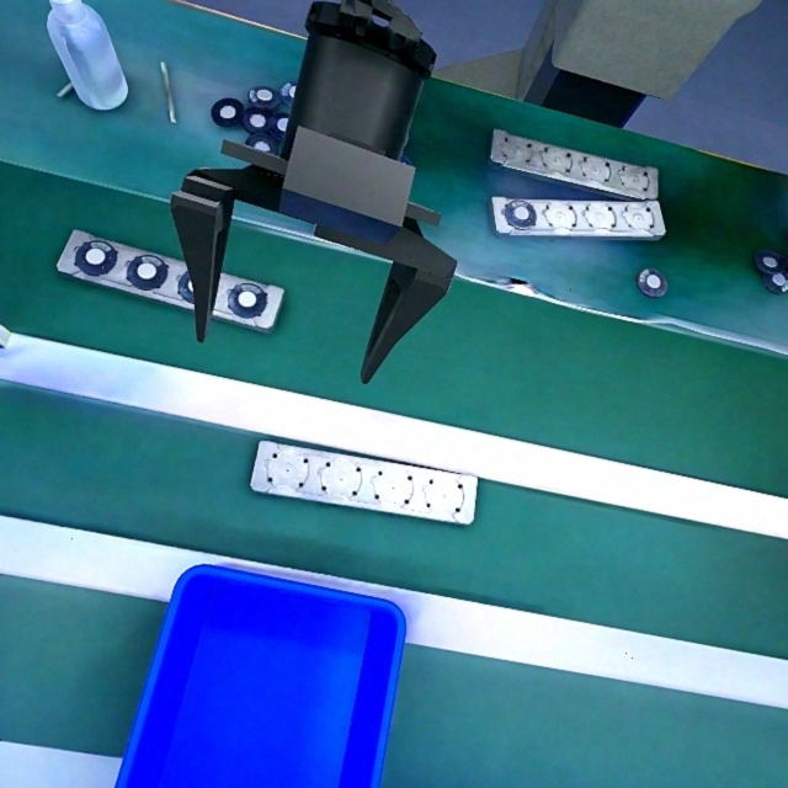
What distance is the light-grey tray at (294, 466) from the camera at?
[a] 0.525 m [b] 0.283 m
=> a
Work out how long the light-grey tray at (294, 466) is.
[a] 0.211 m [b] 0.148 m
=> a
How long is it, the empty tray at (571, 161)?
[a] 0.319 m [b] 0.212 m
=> b
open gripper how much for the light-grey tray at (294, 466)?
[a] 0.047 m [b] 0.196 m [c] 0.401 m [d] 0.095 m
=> a
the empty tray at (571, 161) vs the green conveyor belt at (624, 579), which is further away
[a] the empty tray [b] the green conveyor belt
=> a
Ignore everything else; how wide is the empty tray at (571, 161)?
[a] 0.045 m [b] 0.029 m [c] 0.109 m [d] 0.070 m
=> a
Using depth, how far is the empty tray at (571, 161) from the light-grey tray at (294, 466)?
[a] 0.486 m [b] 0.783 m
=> a
